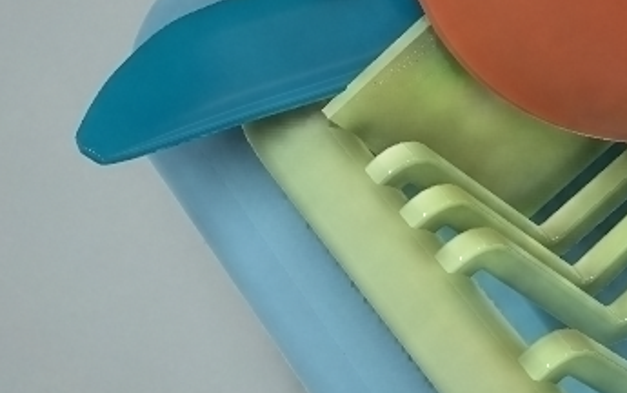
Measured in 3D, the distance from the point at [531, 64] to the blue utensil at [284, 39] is 0.032 meters.
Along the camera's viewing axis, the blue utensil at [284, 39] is 0.371 meters out.
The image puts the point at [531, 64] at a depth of 0.363 meters.
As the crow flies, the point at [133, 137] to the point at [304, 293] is 0.033 meters.
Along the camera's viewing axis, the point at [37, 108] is 0.535 meters out.
